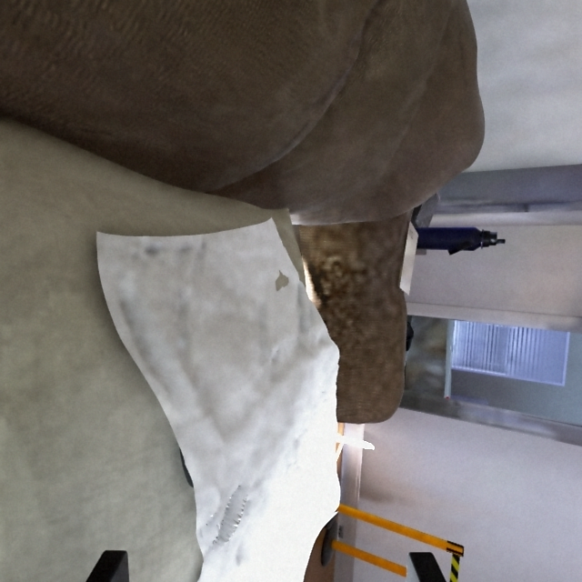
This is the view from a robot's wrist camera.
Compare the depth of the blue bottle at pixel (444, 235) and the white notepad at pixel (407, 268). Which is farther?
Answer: the blue bottle
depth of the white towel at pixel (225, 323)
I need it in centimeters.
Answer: approximately 23.9 cm
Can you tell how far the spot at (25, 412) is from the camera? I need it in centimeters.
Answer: approximately 16.4 cm
